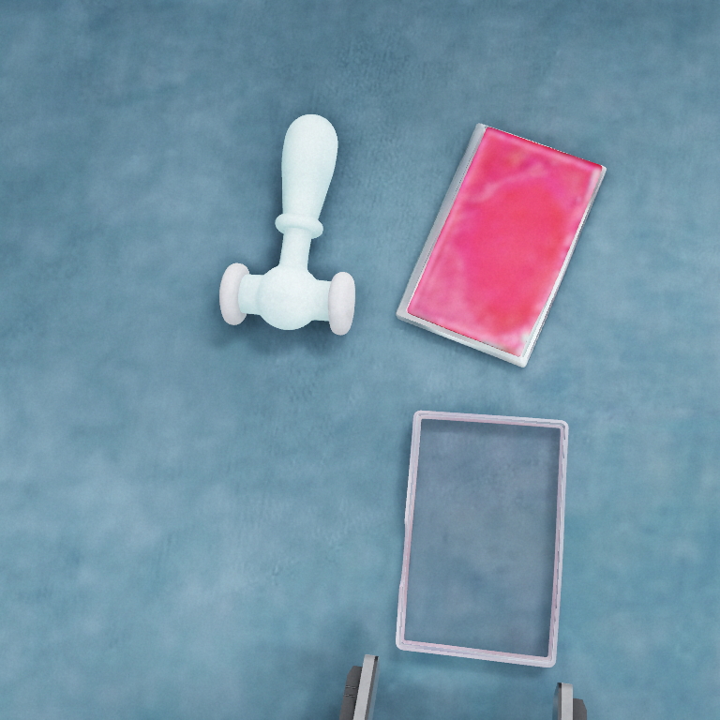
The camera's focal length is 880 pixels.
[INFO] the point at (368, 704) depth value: 0.41 metres.
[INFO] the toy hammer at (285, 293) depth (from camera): 0.48 metres.
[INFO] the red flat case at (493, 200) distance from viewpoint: 0.50 metres.
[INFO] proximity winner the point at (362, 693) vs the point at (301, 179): The point at (362, 693).
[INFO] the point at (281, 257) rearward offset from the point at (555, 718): 0.08 metres.
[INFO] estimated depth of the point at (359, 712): 0.41 metres.
